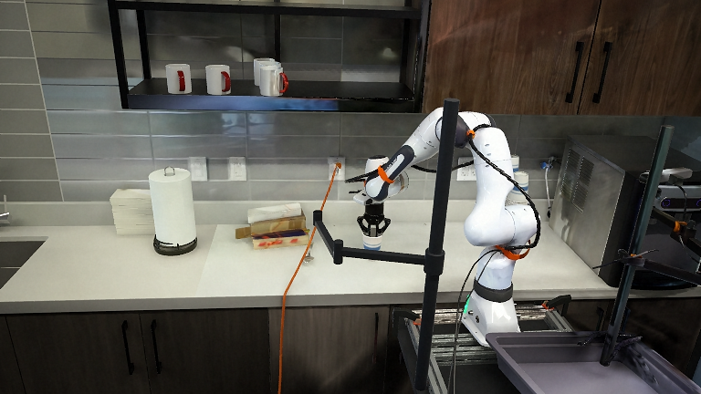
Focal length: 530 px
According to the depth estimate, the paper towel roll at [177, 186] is 6.6 ft from the camera.
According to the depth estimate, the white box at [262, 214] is 7.3 ft from the camera.
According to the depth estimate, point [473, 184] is 8.1 ft from the camera.
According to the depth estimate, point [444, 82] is 6.3 ft from the camera.
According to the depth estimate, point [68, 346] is 6.3 ft from the camera.
